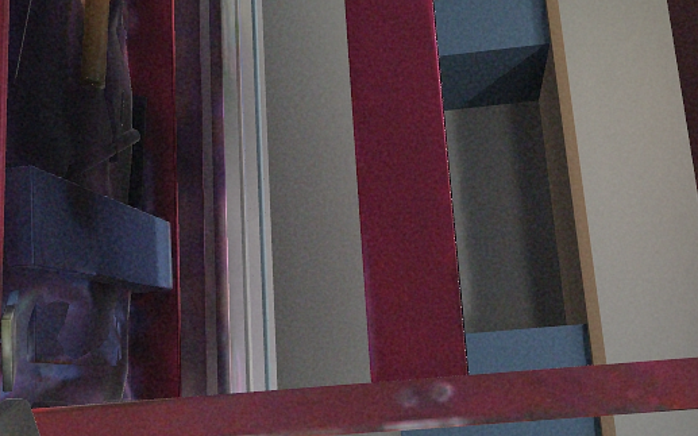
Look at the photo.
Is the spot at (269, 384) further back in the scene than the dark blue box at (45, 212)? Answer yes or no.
yes
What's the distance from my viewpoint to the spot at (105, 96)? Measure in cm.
It's about 80.3 centimeters away.
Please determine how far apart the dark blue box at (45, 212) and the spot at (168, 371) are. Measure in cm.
About 28.5 centimeters.
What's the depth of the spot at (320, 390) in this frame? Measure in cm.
It's about 48.6 centimeters away.
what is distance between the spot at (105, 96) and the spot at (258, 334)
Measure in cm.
Estimated: 46.7 centimeters.
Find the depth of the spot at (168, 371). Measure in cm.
85.0 centimeters or so.
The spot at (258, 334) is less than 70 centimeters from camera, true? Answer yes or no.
no
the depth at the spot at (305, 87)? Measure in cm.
It's 177.2 centimeters away.
